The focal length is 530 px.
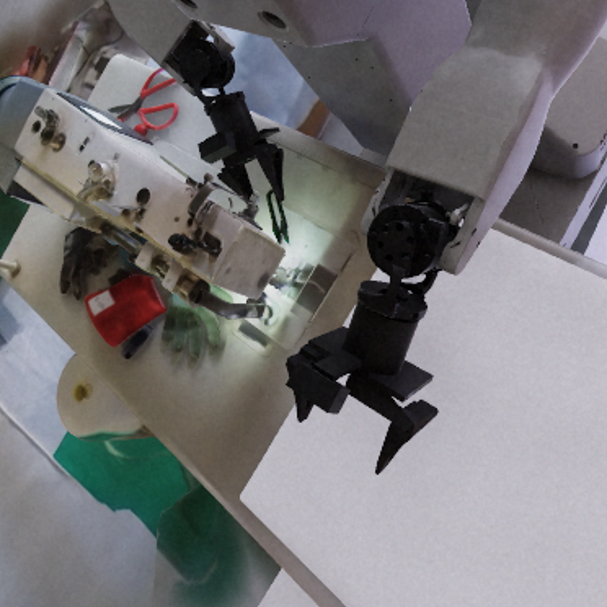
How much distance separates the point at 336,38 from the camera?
0.493 m

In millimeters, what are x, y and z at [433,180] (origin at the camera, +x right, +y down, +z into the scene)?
(103, -102, 431)

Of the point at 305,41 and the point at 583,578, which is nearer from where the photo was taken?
the point at 305,41

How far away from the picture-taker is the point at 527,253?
2.087 ft

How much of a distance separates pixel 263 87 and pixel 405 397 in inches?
41.75

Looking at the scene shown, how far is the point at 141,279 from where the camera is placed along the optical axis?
0.877 m

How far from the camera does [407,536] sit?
645mm

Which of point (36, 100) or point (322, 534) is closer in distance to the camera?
point (322, 534)

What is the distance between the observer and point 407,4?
560mm

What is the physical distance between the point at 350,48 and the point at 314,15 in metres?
0.142

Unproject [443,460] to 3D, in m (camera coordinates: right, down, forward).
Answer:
(0.158, 0.178, 0.640)

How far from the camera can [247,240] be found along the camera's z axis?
22.55 inches

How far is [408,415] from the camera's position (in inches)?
18.26

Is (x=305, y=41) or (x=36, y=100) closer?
(x=305, y=41)

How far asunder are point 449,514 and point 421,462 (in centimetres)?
6.0

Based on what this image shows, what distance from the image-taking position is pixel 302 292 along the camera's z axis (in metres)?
0.760

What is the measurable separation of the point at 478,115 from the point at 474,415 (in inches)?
13.95
